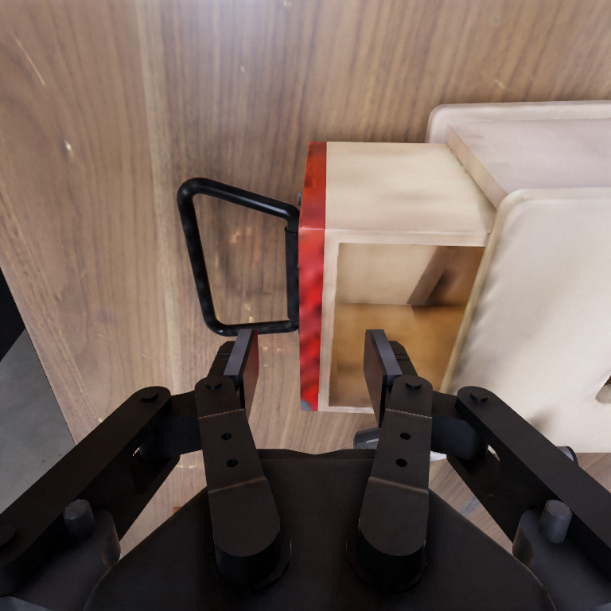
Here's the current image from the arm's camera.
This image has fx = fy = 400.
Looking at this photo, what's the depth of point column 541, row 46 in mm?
189 mm
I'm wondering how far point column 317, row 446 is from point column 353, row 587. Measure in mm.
371 mm
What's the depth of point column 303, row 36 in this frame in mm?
186 mm
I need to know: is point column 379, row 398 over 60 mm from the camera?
yes
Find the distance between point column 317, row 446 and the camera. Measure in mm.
428 mm
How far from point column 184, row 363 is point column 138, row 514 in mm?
237 mm
